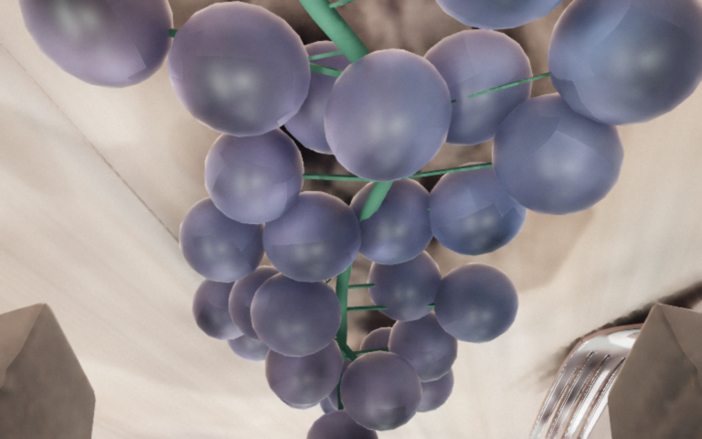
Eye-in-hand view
i need the depth for the metal utensil at (610, 349)
Use m. -> 0.150 m.
Which of these is closer to the viewer: the spot at (639, 268) or the dark purple grapes at (544, 157)? -> The dark purple grapes at (544, 157).
Depth ordering question: the spot at (98, 354) in front of the spot at (73, 198) relative to the camera? Answer yes or no. -> No.
What is the true 3D distance from the spot at (421, 211) to the metal utensil at (610, 349)? Use m. -> 0.108 m.
the spot at (478, 267) vs the spot at (134, 247), which is further away -> The spot at (134, 247).
What's the distance to the spot at (421, 211) from the camera position? Use m. -> 0.081 m.
Give me the depth of the spot at (499, 244). Use m. -> 0.079 m.
